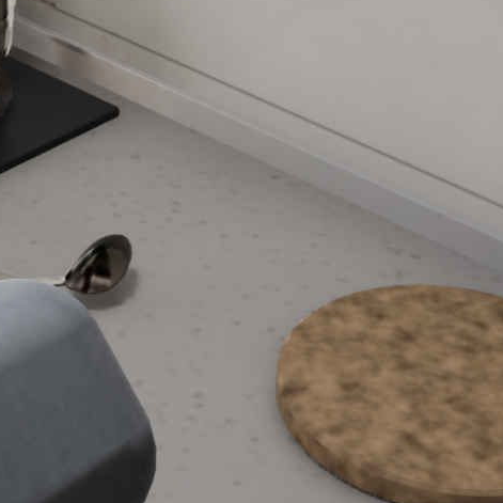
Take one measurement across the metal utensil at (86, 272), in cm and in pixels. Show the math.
Real size ~ 4.4 cm
Edge pixels: (78, 257), (99, 293)
Size in pixels = sqrt((99 - 78)**2 + (293 - 257)**2) = 42 px
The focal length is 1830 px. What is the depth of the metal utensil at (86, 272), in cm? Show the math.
Depth = focal length * real size / size in pixels = 1830 * 4.4 / 42 = 191.7 cm
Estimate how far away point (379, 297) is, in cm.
186.4
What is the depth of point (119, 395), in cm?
75.9
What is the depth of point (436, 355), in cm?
178.3
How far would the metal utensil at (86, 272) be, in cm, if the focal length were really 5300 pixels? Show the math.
Depth = focal length * real size / size in pixels = 5300 * 4.4 / 42 = 555.2 cm
